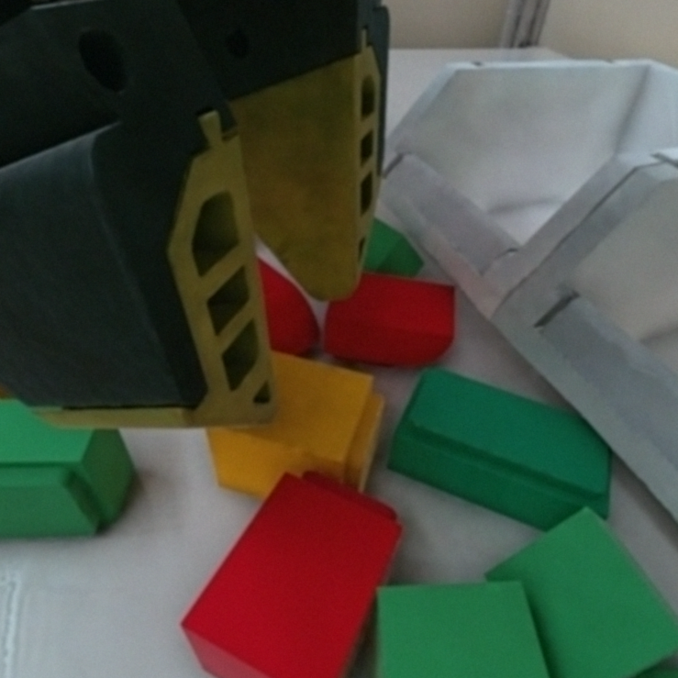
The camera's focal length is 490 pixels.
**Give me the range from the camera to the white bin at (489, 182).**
Approximately 28 centimetres

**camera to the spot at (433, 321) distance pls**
Approximately 18 centimetres

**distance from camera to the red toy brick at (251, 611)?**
Approximately 10 centimetres

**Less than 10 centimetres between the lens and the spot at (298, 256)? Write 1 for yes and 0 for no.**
0

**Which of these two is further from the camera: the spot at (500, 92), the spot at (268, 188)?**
The spot at (500, 92)

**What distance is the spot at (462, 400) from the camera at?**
Approximately 15 centimetres

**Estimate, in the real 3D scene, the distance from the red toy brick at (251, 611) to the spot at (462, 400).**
Approximately 9 centimetres

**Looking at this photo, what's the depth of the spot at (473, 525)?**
Approximately 15 centimetres

